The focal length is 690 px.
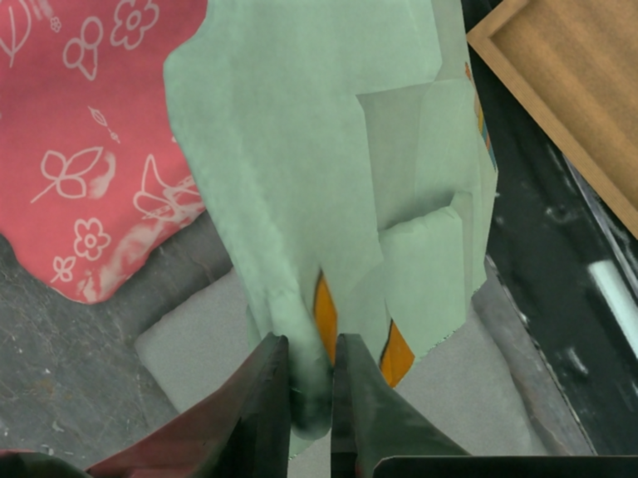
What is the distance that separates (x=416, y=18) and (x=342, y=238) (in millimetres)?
87

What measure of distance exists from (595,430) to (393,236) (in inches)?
10.18

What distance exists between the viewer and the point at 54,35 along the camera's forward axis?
417 millimetres

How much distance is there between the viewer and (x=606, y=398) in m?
0.393

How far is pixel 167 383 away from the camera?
0.458 m

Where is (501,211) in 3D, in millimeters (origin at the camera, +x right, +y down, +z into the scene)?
(102, -16, 385)

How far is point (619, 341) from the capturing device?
383mm

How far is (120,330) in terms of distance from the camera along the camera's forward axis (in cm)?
49.2

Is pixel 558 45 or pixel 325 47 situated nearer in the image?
pixel 325 47

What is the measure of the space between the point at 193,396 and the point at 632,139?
0.305 metres

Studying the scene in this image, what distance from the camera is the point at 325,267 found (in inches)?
6.49

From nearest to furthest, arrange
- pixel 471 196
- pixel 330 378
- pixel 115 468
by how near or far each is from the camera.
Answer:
pixel 115 468 < pixel 330 378 < pixel 471 196

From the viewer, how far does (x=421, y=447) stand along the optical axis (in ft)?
0.267

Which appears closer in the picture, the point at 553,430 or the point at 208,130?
the point at 208,130

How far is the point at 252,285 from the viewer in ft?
0.487

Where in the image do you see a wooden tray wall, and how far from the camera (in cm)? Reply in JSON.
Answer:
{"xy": [592, 167], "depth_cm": 33.9}

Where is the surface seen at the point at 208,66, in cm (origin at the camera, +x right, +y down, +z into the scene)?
(-2.5, -4.0, 15.8)

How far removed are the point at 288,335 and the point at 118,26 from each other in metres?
0.320
